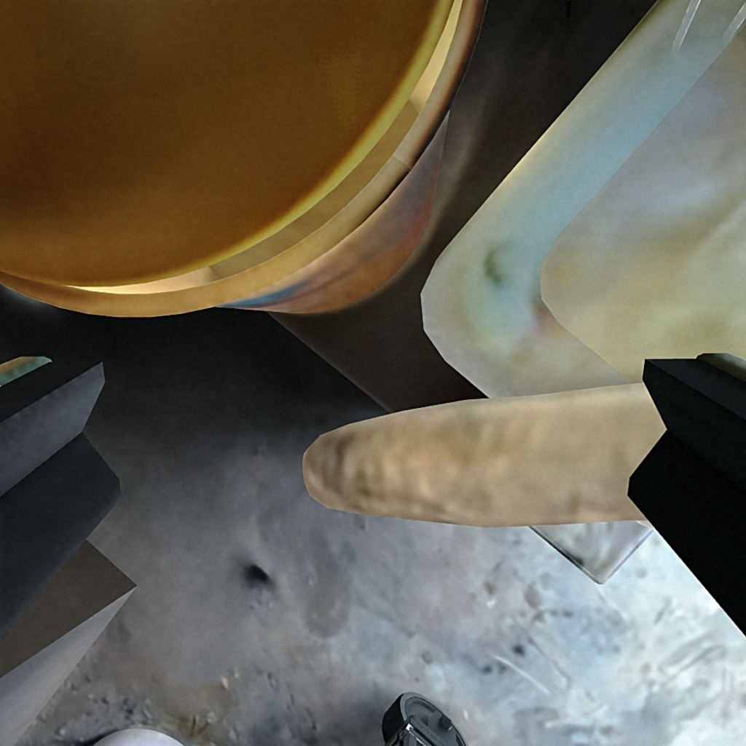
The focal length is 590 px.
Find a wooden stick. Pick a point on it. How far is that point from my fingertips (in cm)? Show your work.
Where the fingertips would meet: pixel (373, 399), depth ≈ 9.9 cm
Wooden stick: pixel (440, 454), depth ≈ 22.3 cm
Ahead = object depth − fingertip depth = 22.3 − 9.9 = 12.4 cm
Right of the fingertips ≈ 2.5 cm
Down from the fingertips ≈ 2.6 cm
Total distance = √(ahead² + right² + down²) = √(12.4² + 2.5² + 2.6²) = 12.9 cm
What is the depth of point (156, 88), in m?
0.232
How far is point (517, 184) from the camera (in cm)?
25.2
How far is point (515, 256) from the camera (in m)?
0.238
